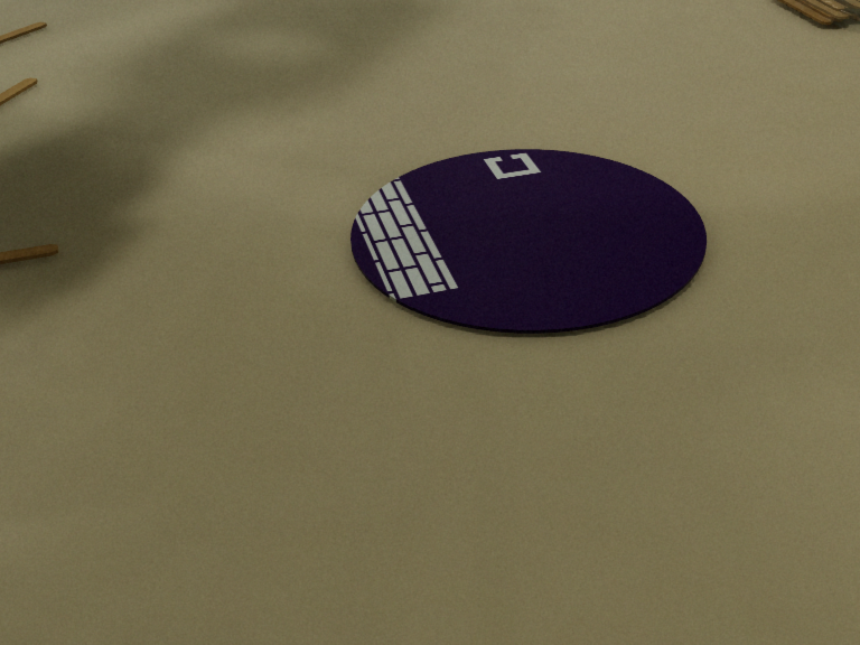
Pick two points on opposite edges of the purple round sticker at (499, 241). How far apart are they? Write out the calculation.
True size ≈ 11.7 cm
Edge pixels: (350, 241), (706, 241)
Size in the image = 706 - 350 = 356 px
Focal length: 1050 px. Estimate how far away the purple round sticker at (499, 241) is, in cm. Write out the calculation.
Depth = focal length × true size / size in the image = 1050 × 11.7 / 356 = 34.5 cm
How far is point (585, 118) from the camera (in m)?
0.433
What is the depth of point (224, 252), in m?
0.343
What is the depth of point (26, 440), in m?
0.267
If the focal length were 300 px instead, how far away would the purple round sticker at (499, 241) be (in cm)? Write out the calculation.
Depth = focal length × true size / size in the image = 300 × 11.7 / 356 = 9.9 cm
